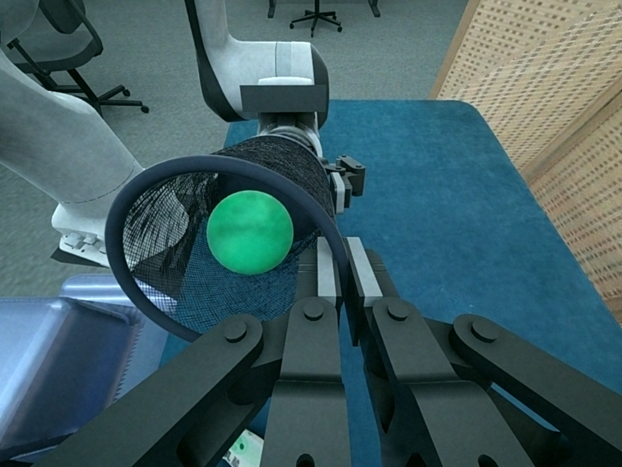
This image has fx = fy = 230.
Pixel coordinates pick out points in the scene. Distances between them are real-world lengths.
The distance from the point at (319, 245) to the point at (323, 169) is 3 inches.
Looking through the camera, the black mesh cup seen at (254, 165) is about 3 inches away.
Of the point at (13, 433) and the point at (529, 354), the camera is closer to the point at (529, 354).
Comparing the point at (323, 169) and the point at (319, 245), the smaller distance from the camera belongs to the point at (319, 245).
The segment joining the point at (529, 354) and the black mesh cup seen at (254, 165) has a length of 3 inches.
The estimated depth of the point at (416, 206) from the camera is 19 inches.
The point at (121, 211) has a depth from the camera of 3 inches.
